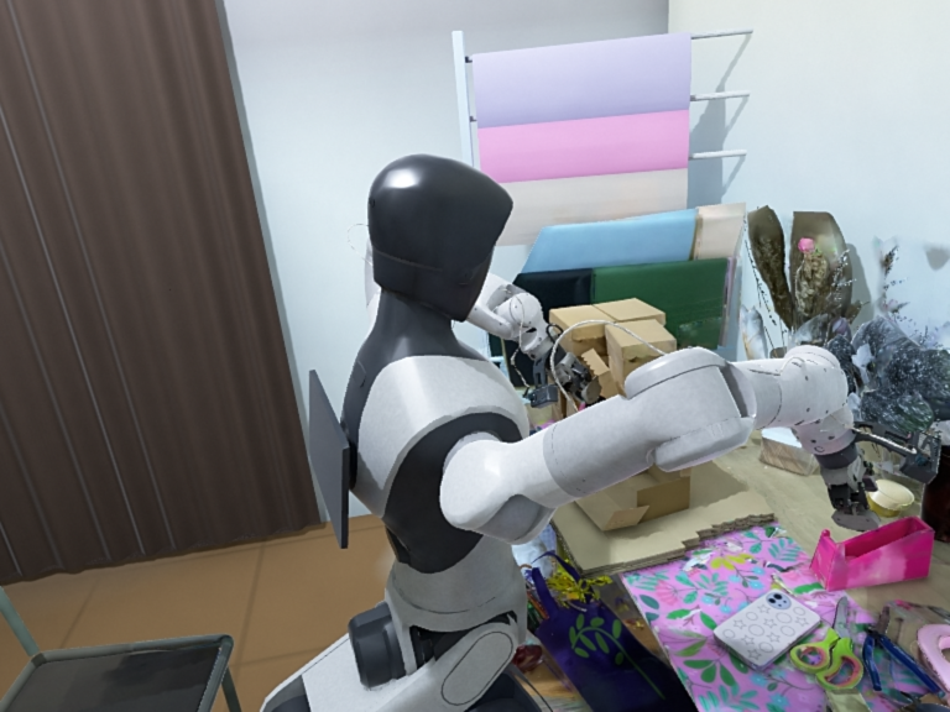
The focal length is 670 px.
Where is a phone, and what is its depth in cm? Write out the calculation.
Location: (766, 643)
Edges: (748, 605), (785, 651)
Span in pixels = √((785 − 748)² + (651 − 605)²) = 59 px
True span ≈ 8.6 cm
Depth = focal length × true span / span in pixels = 670 × 8.6 / 59 = 97.7 cm
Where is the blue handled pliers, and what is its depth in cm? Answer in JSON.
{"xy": [875, 634], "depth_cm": 95.3}
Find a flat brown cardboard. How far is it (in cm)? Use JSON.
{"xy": [659, 535], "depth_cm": 118.2}
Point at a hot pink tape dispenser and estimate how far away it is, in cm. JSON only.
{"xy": [840, 567], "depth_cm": 103.5}
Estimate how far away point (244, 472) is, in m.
2.519
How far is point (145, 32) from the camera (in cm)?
196.8
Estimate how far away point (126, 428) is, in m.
2.409
